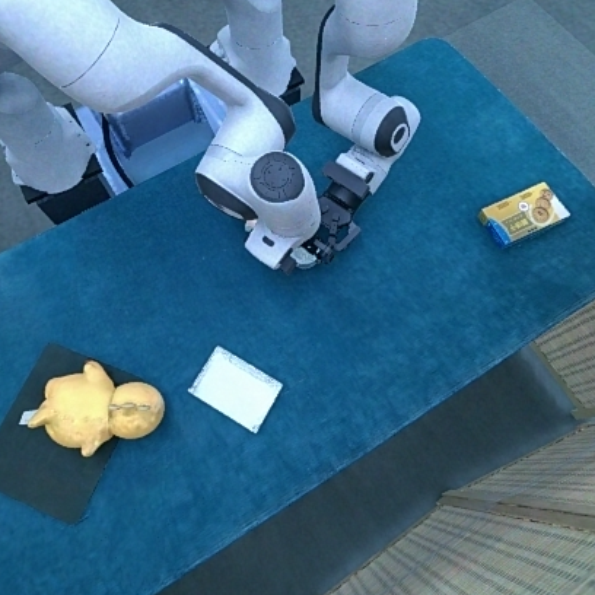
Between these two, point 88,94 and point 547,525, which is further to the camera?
point 547,525

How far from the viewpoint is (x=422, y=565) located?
116.7 cm

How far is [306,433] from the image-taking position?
933 millimetres

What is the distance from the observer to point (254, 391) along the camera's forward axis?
0.953 m

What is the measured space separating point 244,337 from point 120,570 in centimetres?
43.0

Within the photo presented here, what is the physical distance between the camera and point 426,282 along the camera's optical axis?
40.52 inches

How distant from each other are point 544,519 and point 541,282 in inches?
16.84

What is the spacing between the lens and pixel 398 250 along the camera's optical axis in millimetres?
1052

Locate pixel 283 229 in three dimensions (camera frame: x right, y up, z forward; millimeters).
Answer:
(-21, 100, 763)

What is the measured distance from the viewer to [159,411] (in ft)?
2.907

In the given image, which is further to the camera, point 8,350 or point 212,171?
point 8,350

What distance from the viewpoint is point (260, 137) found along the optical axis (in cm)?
71.6

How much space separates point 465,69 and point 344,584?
1.352 metres

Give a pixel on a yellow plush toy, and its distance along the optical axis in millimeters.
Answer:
[88, 404], 852 millimeters

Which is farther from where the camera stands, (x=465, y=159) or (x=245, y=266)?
(x=465, y=159)

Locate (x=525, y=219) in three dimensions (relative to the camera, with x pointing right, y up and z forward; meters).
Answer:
(0.454, 0.157, 1.044)

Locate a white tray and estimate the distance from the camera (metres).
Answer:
[238, 401], 0.947 metres

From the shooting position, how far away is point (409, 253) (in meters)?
1.050

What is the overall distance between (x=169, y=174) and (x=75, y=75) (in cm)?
58.4
